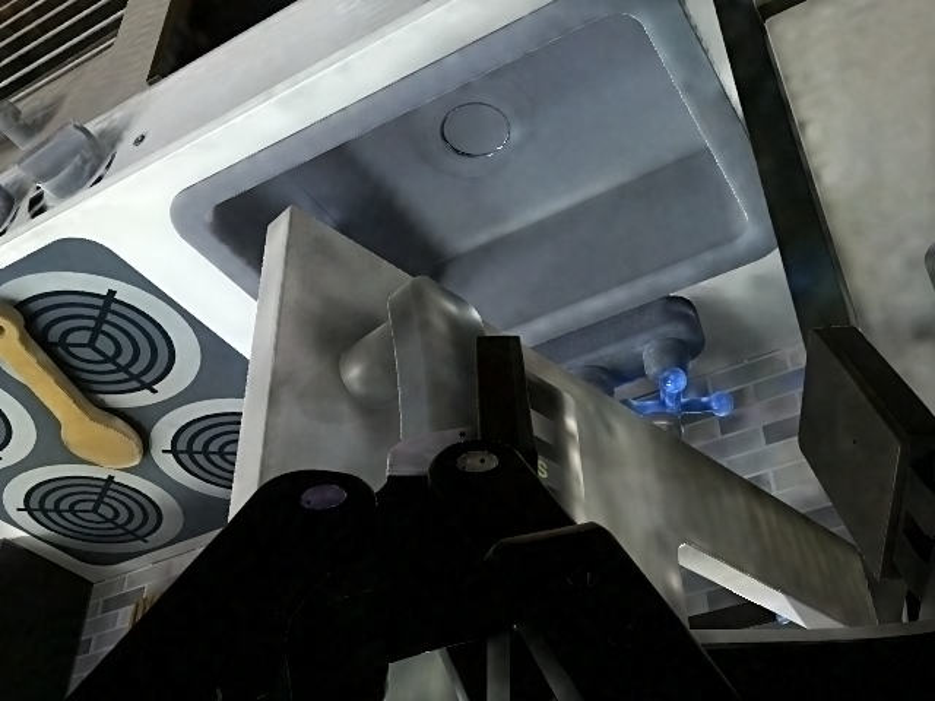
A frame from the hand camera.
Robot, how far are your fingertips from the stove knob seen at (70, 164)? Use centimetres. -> About 44.5 centimetres from the stove knob seen at (70, 164).
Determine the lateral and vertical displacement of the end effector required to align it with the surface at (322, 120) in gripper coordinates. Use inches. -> Aligning the claw with the surface at (322, 120) in the gripper's frame takes 3.5 inches to the left and 0.8 inches down.
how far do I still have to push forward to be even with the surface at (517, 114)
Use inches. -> Estimated 15.7 inches.
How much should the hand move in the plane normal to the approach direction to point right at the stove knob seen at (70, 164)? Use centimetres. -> The in-plane displacement from the gripper axis to the stove knob seen at (70, 164) amounts to 22.5 centimetres to the left and 5.5 centimetres down.
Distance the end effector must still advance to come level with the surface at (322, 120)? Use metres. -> About 0.312 metres along the axis.
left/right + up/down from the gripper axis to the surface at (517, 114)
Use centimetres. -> To center the surface at (517, 114) on the tool axis, the gripper moves 0.1 centimetres to the right and 3.4 centimetres down.
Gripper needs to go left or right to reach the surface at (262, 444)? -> From what I can see, left.
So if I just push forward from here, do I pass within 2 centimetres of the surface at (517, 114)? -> No
